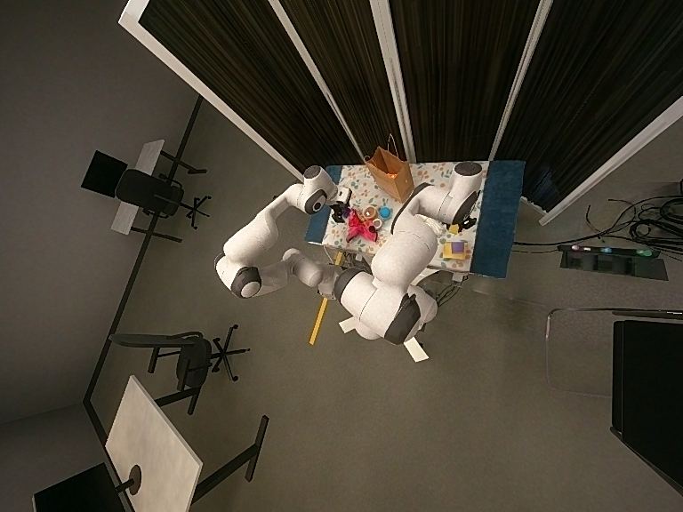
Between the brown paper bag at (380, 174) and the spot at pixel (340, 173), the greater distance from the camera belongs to the spot at pixel (340, 173).
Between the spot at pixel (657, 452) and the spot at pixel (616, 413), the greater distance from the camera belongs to the spot at pixel (616, 413).
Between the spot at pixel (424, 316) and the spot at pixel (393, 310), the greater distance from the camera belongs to the spot at pixel (424, 316).
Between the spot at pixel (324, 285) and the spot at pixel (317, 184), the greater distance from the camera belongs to the spot at pixel (324, 285).
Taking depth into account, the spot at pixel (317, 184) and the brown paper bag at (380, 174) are 17.9 in apart.
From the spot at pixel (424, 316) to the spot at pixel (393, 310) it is 13.1 in.
